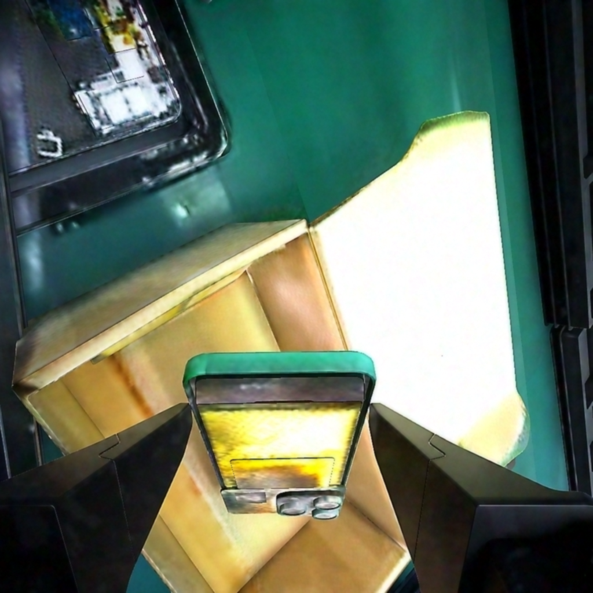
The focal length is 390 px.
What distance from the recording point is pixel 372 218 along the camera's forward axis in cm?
20.3

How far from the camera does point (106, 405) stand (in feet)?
0.68

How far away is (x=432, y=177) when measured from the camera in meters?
0.23

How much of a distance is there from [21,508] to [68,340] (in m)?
0.07

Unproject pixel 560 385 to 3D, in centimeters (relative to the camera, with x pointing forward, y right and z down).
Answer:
(59.6, 40.5, 13.6)

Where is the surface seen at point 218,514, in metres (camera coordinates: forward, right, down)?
(0.262, -0.052, 0.147)

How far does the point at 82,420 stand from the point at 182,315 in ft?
0.24

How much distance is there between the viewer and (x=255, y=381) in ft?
0.44

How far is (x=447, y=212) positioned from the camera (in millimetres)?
249

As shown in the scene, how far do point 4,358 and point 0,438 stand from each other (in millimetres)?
45

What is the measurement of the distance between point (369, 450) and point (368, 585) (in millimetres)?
102

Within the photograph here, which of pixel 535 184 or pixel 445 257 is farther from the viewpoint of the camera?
pixel 535 184

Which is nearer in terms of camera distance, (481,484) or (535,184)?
(481,484)

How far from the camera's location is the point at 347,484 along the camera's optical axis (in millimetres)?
299

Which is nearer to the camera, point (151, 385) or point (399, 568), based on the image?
point (151, 385)

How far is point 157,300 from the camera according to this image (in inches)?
5.34

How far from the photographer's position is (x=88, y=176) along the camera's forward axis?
18.0cm
